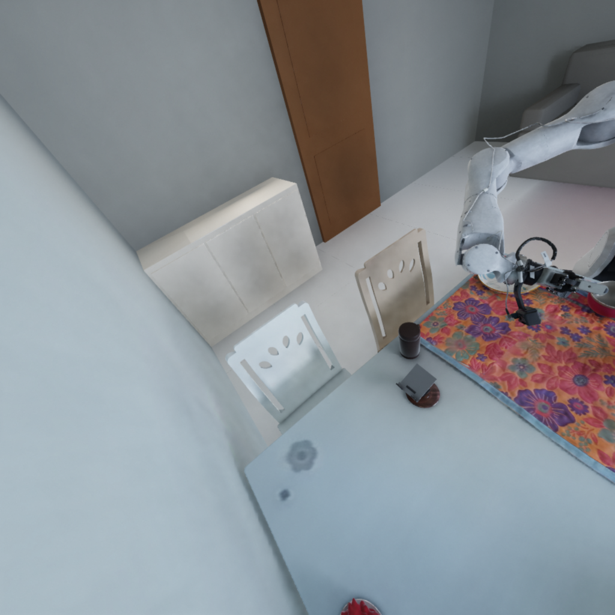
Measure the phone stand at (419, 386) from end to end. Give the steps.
Physical size ≈ 11.6 cm
Endpoints: (407, 374), (436, 403)
Size in pixels = √((436 - 407)² + (403 - 374)²) = 41 px
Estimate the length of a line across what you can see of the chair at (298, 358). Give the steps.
Physical size ≈ 37.6 cm
Endpoints: (252, 394), (326, 338)
Size in pixels = √((326 - 252)² + (394 - 338)²) = 93 px
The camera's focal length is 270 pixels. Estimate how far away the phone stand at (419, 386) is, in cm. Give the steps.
Depth = focal length × physical size / size in pixels = 270 × 11.6 / 41 = 76.4 cm
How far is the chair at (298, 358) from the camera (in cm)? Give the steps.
Depth = focal length × physical size / size in pixels = 270 × 37.6 / 93 = 109.2 cm
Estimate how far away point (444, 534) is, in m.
0.60
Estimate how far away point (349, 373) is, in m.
1.28
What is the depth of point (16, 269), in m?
0.48
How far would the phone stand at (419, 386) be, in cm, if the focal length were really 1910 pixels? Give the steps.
Depth = focal length × physical size / size in pixels = 1910 × 11.6 / 41 = 540.4 cm
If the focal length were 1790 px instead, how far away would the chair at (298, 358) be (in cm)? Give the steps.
Depth = focal length × physical size / size in pixels = 1790 × 37.6 / 93 = 723.7 cm
